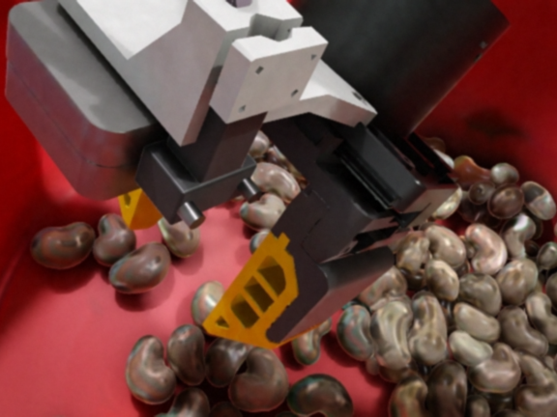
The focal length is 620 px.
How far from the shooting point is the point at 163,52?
0.116 metres

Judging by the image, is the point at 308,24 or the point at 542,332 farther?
the point at 542,332

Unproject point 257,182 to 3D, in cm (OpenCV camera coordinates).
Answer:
(-1.2, -1.5, 36.1)

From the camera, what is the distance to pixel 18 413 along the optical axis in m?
0.296

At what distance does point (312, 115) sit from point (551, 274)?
25.0 cm

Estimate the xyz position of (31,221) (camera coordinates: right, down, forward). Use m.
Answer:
(-0.132, 0.007, 0.335)

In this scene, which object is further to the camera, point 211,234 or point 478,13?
point 211,234

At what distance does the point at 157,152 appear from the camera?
131 mm

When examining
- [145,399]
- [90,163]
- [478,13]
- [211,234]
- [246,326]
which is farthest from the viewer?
[211,234]

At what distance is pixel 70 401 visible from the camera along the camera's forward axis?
30.4cm

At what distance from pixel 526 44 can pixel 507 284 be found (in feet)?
0.444

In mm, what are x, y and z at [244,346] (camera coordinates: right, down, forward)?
(-17, 70, 313)

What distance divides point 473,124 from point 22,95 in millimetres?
306

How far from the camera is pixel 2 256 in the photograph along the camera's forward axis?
0.322 metres

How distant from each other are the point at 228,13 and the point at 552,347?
0.306 meters

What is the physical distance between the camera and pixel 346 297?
0.213m

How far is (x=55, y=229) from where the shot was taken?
12.59 inches

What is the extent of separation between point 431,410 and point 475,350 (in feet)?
0.126

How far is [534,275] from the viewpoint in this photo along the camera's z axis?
0.350m

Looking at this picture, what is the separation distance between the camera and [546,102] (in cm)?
35.1

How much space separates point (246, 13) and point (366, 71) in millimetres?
71

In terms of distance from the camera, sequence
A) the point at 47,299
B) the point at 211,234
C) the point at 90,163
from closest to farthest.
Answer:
the point at 90,163
the point at 47,299
the point at 211,234

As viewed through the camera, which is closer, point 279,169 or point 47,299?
point 47,299
